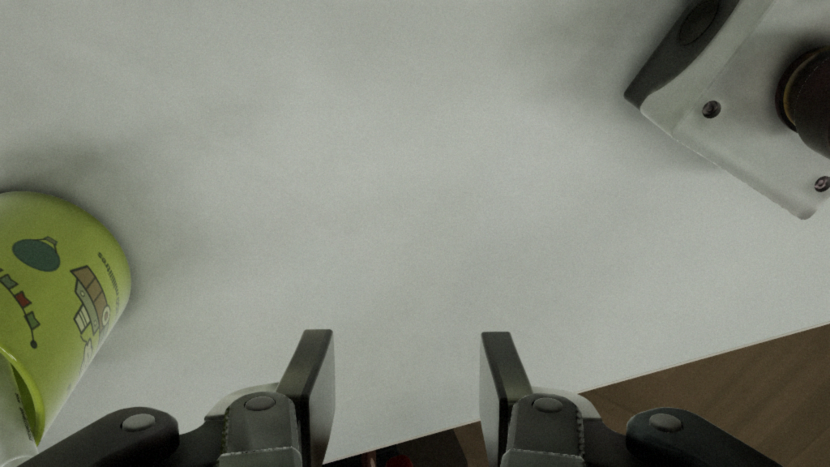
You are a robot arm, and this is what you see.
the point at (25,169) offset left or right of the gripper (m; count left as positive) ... +0.175
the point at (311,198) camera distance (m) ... 0.318
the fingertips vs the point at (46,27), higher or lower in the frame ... lower
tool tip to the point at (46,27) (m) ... 0.223
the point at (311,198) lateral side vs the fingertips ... left
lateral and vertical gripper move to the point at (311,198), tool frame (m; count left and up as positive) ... +0.047, +0.014
